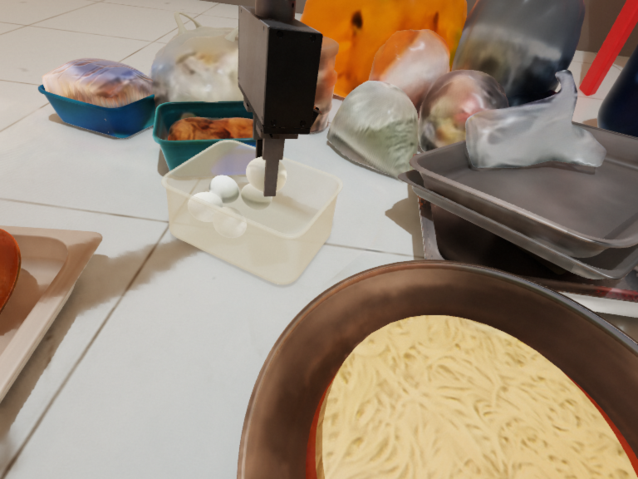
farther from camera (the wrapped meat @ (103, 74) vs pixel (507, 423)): The wrapped meat @ (103, 74)
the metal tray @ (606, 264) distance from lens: 0.406 m
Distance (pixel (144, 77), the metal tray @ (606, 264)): 0.773 m
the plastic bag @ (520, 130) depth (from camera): 0.554 m
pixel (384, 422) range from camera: 0.294 m
